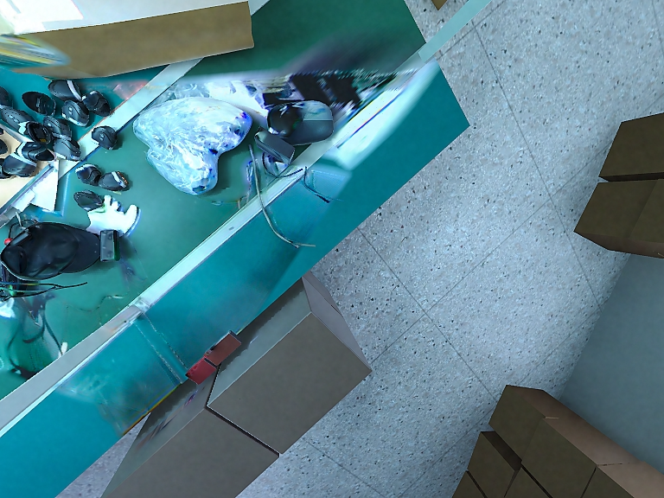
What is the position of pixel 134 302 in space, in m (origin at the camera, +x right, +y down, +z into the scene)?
(-0.692, 0.186, 0.821)

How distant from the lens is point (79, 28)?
1.507 ft

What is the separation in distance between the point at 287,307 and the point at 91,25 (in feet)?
3.02

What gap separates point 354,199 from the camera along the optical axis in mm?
919

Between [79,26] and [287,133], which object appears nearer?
[79,26]

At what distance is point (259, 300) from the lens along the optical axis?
91.9 cm

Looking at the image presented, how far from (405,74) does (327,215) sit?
59.0 cm

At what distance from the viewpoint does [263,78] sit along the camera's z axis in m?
0.77

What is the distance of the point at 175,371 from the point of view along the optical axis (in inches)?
35.58

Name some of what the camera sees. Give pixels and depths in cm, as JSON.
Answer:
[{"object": "flat tan rectangle", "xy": [17, 184], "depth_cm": 67.0}, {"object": "white papers", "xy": [43, 190], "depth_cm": 69.0}, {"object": "crumpled plastic bag", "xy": [187, 156], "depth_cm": 70.9}]

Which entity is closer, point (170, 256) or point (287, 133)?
point (287, 133)

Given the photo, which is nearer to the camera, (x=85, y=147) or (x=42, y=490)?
(x=85, y=147)

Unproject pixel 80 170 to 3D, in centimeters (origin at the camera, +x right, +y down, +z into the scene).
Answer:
(-74.2, -23.1, 69.3)

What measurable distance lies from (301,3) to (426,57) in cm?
46.0

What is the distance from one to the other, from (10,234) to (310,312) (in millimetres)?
945

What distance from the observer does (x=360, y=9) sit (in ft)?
2.60

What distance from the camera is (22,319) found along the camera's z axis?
2.500 ft

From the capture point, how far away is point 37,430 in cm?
83.8
